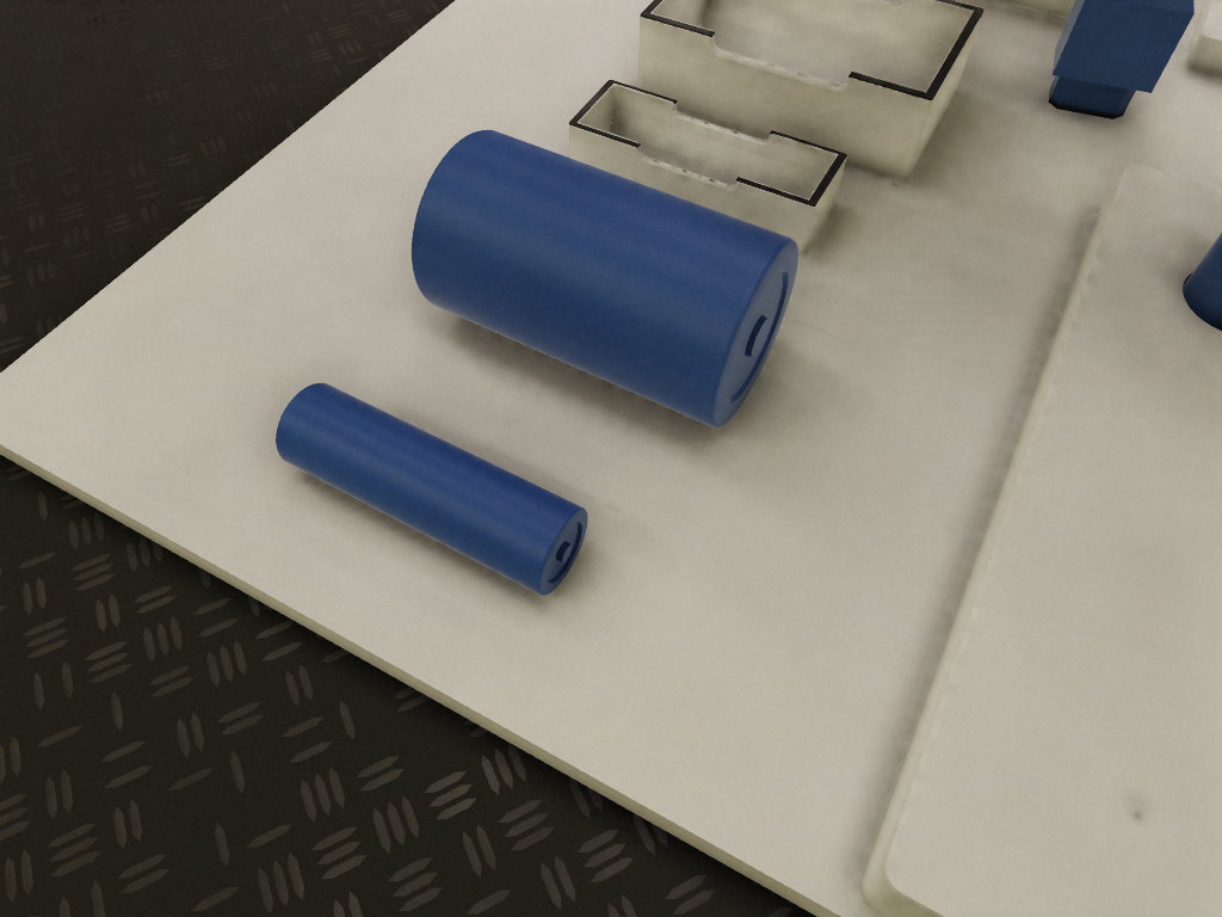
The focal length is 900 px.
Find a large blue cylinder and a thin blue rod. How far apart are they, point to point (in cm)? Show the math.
Large blue cylinder: at (560, 244), depth: about 14.0 cm
Thin blue rod: at (470, 505), depth: about 13.1 cm
Gap in the image plane: about 4.2 cm
Depth gap = 14.0 - 13.1 = 0.9 cm
Distance = sqrt(gap in the image plane^2 + depth gap^2) = sqrt(4.2^2 + 0.9^2) = 4.3 cm
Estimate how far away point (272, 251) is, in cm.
18.2
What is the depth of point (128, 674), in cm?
13.9
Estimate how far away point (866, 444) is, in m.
0.15
